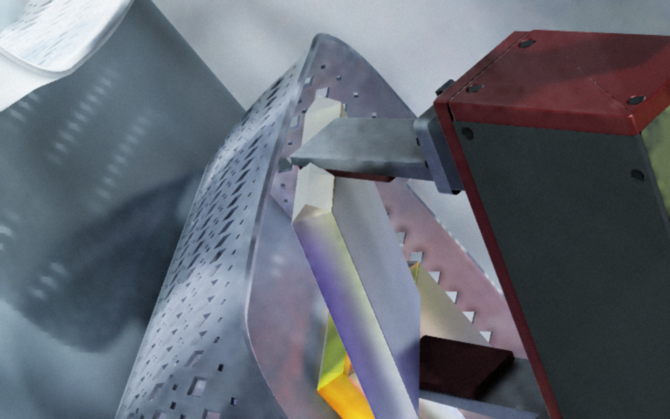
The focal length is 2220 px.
- distance between the purple note pack at column 345, row 208 and pixel column 295, row 404: 6 inches
- estimated depth of the purple note pack at column 345, row 208: 28 inches
- camera depth of pixel column 616, row 319: 25 inches
- direct distance pixel column 182, row 344–pixel column 389, row 328: 3 inches
- distance pixel column 335, row 307 to pixel column 25, row 91: 5 inches
